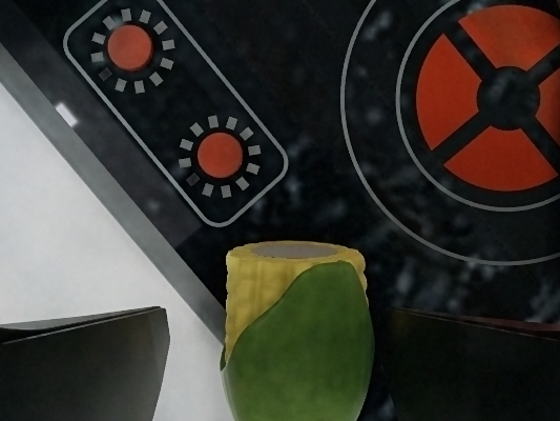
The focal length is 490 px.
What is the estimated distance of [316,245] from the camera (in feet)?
0.39

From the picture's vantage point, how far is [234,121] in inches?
5.13

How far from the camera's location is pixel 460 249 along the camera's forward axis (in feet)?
0.44

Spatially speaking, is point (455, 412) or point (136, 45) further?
point (136, 45)

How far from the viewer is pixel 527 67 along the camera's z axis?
0.439 feet

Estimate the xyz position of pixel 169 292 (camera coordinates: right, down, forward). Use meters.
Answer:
(-0.031, 0.023, 0.135)

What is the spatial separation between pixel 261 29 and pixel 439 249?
76mm

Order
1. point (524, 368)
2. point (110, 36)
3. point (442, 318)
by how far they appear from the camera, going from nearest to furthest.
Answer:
point (524, 368)
point (442, 318)
point (110, 36)

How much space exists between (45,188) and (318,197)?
0.245 ft

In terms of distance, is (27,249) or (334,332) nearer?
(334,332)

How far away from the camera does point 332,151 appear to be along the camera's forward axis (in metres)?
0.13

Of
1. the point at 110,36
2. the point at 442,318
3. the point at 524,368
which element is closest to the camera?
the point at 524,368

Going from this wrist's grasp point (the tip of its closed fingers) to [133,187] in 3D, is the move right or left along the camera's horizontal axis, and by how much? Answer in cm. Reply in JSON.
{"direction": "left", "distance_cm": 3.7}

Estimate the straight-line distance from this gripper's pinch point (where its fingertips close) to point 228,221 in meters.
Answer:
0.03

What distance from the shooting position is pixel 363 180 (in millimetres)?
132

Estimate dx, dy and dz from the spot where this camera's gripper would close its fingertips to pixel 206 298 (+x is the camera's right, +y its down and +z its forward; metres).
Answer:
(-0.018, -0.004, 0.011)

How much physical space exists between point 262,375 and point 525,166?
0.296ft

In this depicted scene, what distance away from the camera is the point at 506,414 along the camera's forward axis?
6.3 cm

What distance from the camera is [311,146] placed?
13.2 cm

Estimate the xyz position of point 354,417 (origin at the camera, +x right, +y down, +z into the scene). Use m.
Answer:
(0.016, 0.044, 0.105)

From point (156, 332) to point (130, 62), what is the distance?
0.07 m

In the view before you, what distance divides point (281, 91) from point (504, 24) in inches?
2.44

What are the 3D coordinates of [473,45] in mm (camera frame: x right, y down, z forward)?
(51, -44, 133)

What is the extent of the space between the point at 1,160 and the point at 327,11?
0.318 feet

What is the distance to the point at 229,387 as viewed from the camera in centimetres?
10.4

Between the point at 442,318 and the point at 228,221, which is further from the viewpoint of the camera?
the point at 228,221
